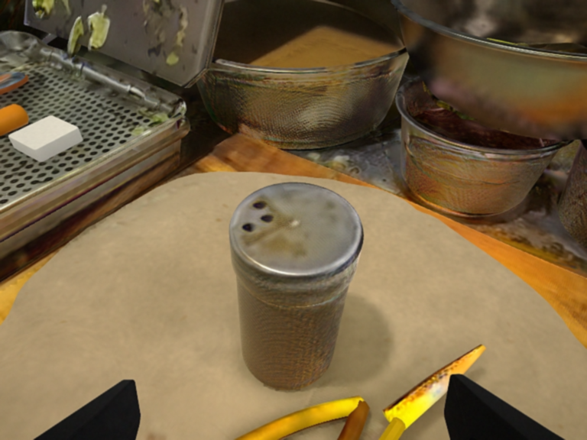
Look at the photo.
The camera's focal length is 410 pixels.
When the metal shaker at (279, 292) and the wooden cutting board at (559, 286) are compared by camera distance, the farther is the wooden cutting board.
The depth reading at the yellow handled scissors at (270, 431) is 22.5 centimeters.
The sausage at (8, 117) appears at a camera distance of 38.1 centimeters.
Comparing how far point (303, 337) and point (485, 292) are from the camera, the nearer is point (303, 337).
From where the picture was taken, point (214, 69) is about 41.2 centimeters away.
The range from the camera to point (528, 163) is 33.5 centimeters.
